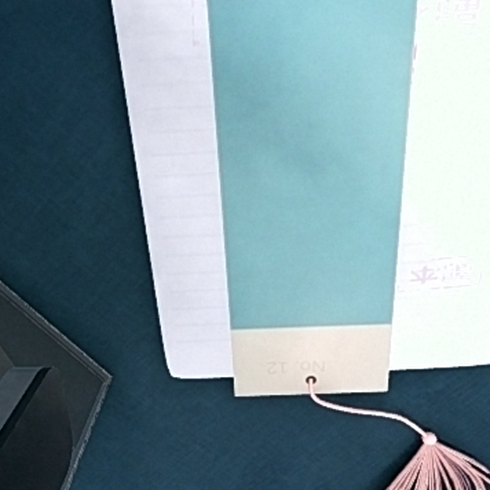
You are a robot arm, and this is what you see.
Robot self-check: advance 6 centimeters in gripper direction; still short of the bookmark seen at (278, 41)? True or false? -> true
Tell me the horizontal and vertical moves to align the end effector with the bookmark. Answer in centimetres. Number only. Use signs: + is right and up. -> -0.2, +5.8
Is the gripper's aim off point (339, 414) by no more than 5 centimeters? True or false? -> false
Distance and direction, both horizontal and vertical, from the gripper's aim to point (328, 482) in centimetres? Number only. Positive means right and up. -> +2.6, -14.5
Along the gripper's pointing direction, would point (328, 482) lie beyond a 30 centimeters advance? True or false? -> false
